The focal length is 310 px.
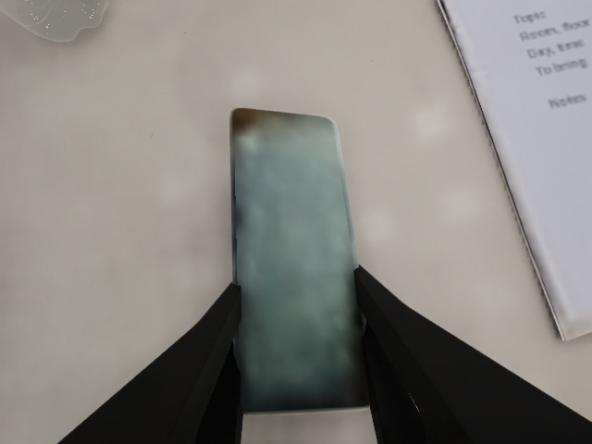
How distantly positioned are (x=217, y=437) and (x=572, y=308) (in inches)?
6.60

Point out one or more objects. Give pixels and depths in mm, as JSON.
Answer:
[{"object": "green rectangular block", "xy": [297, 162], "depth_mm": 111}]

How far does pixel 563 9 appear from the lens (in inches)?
7.36

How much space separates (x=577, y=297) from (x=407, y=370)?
0.15m

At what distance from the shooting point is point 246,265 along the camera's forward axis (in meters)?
0.10

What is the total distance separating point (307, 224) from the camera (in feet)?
0.35

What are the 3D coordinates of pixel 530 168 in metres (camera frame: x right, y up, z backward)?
(0.125, 0.028, -0.167)

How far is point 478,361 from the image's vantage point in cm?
5.7

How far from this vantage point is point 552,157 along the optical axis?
0.551 feet

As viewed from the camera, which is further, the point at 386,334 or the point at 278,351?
the point at 278,351

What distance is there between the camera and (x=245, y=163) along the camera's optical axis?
11.1cm

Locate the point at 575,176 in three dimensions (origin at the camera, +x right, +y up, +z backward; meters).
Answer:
(0.148, 0.024, -0.166)

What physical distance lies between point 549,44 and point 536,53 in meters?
0.01

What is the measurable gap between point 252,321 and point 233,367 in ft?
0.05

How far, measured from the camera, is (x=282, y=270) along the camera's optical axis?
4.07 inches

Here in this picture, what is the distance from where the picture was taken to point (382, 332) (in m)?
0.08

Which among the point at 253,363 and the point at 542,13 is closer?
the point at 253,363

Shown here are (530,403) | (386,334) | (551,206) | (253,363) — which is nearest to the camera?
(530,403)
